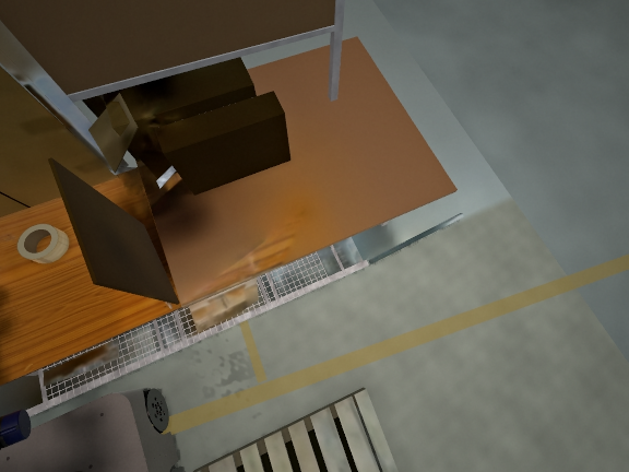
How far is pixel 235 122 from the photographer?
3.174 feet

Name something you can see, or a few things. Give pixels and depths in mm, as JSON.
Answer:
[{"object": "white tape roll", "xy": [28, 246], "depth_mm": 1079}]

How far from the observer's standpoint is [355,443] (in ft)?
4.859

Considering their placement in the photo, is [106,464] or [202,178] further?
[106,464]

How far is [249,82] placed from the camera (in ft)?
3.236

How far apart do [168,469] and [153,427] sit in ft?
0.577

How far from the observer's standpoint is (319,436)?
4.899 feet

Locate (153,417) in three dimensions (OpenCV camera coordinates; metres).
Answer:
(-0.679, 0.767, 1.465)

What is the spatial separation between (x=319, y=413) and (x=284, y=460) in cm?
23.4

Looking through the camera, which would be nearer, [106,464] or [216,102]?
[216,102]

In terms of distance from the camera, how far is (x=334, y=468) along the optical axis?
145.0cm

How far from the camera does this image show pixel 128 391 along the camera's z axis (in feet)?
4.710

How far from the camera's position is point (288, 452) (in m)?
1.491

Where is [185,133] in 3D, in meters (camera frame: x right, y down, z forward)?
(-0.358, -0.287, 0.955)

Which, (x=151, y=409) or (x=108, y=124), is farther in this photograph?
(x=151, y=409)

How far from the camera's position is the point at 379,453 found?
1.464 metres

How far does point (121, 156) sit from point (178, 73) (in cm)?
29.0

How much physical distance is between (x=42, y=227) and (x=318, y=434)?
1.313 metres
